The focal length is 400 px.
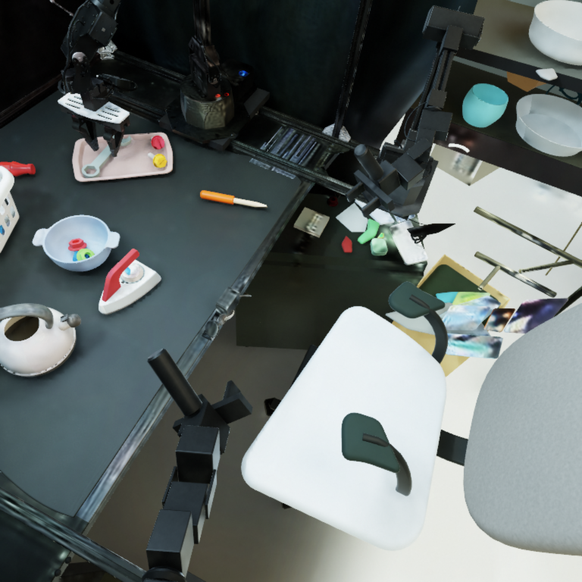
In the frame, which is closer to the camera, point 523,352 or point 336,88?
point 523,352

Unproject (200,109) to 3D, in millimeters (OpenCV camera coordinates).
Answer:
(-219, -438, 976)

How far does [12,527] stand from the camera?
57.0 cm

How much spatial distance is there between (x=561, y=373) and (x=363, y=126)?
0.747 m

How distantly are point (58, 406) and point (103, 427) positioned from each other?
0.085m

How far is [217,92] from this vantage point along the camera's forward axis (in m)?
0.971

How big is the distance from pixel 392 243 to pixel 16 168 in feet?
3.089

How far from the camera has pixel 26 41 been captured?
991 mm

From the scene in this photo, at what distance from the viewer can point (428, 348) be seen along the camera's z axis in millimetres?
1385

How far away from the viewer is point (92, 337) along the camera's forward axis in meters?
0.732

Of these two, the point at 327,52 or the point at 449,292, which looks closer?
the point at 327,52

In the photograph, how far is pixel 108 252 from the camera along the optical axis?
2.615 feet

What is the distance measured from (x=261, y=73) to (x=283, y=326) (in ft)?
2.601

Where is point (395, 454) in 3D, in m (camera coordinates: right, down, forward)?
(0.195, 0.303, 0.750)

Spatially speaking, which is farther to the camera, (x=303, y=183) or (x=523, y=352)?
(x=303, y=183)

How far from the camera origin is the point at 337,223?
1162 mm

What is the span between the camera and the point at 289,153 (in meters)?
1.060
